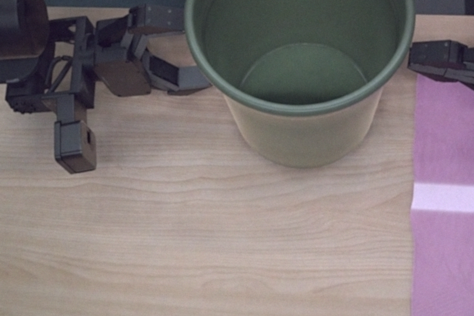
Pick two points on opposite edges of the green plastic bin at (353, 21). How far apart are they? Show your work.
Real size ≈ 18.6 cm
Edge pixels: (196, 63), (402, 63)
Size in the image = 402 − 196 = 206 px
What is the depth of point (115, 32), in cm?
73.3
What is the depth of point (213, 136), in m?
0.849
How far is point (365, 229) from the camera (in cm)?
79.5
